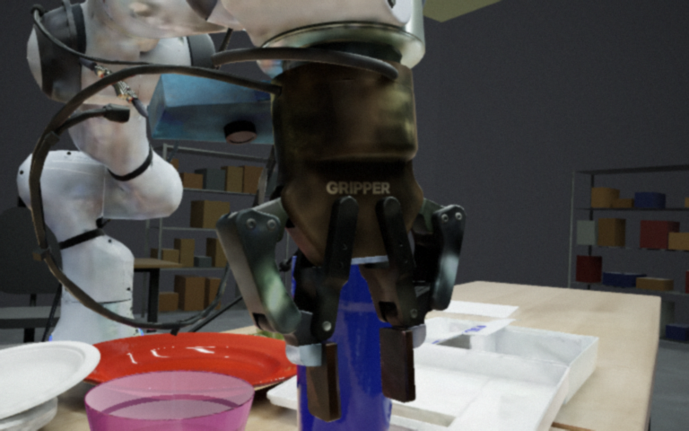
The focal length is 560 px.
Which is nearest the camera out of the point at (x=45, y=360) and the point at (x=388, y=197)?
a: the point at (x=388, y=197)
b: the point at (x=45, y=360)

a

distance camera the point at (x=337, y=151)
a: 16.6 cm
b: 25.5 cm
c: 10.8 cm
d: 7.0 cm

b

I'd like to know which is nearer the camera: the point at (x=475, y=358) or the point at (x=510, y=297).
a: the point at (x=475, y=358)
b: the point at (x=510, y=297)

a

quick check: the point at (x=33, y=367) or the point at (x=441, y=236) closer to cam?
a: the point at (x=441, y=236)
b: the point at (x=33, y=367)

a

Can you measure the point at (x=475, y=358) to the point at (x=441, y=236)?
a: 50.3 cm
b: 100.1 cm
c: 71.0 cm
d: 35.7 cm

d

